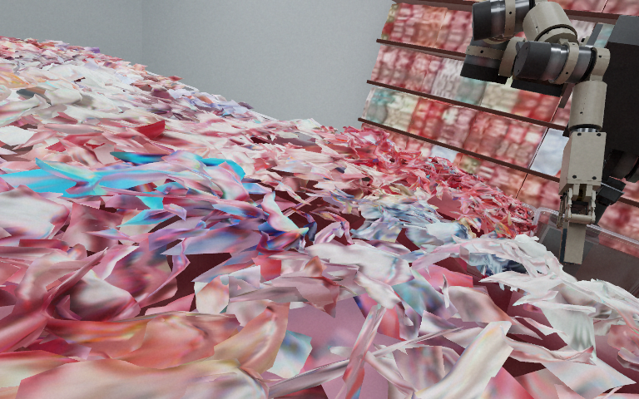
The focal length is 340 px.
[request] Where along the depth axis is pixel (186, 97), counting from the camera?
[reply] I'd say 96.2 centimeters.
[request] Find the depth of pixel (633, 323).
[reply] Approximately 23.8 centimeters.
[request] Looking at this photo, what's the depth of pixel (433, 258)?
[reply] About 30.4 centimeters from the camera.
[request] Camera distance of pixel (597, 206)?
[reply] I'd estimate 101.0 centimeters.
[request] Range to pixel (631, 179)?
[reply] Somewhere near 96.3 centimeters.
